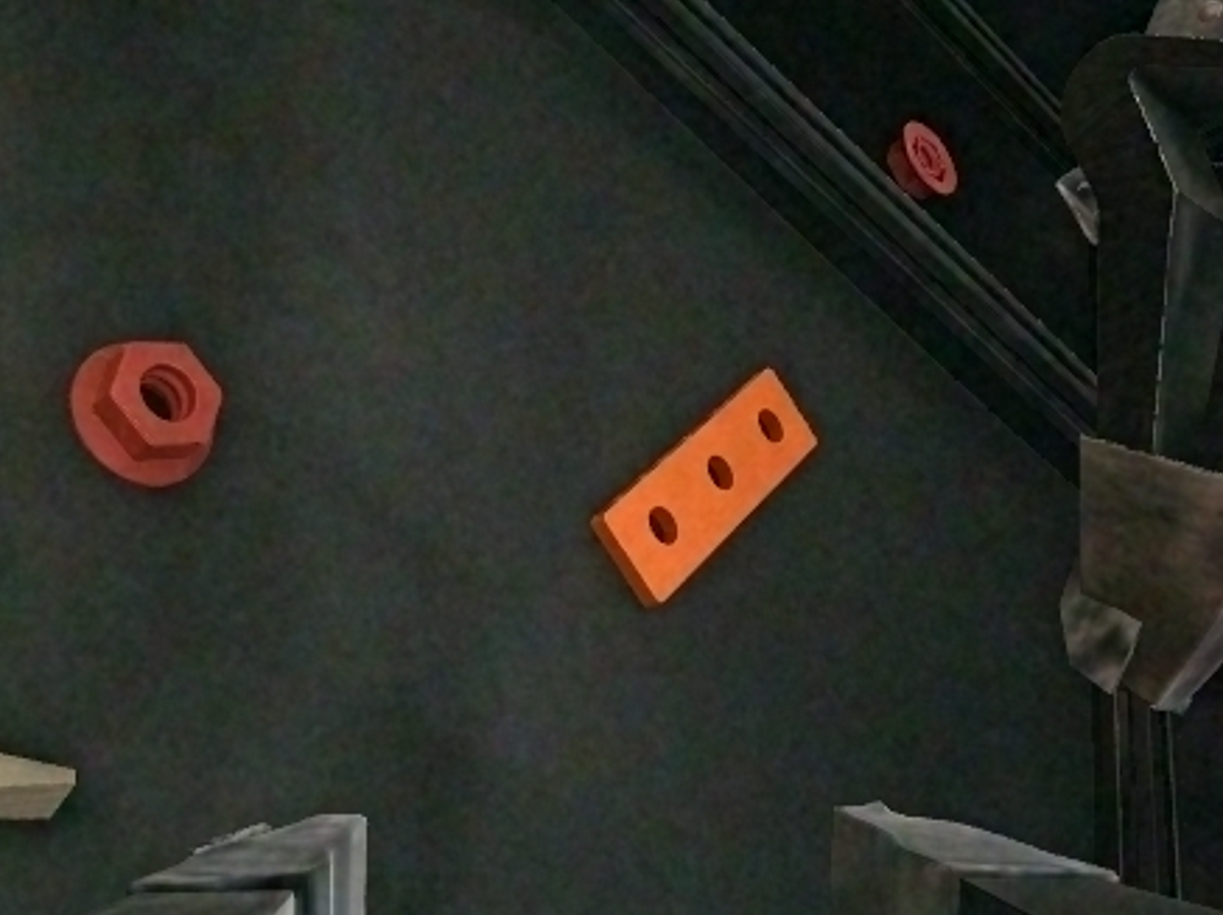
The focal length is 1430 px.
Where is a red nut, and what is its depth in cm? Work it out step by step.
Pixel: (99, 398)
Edge pixels: (70, 414), (215, 414)
Apparent size = 215 - 70 = 145 px
Real size ≈ 3.0 cm
Depth = focal length * real size / apparent size = 1430 * 3.0 / 145 = 29.6 cm
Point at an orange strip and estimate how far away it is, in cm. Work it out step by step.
Pixel: (709, 519)
Edge pixels: (672, 448), (738, 522)
Apparent size = sqrt((738 - 672)^2 + (522 - 448)^2) = 99 px
Real size ≈ 3.1 cm
Depth = focal length * real size / apparent size = 1430 * 3.1 / 99 = 44.8 cm
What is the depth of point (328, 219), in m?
0.379
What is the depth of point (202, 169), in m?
0.358
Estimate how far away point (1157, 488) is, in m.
0.172
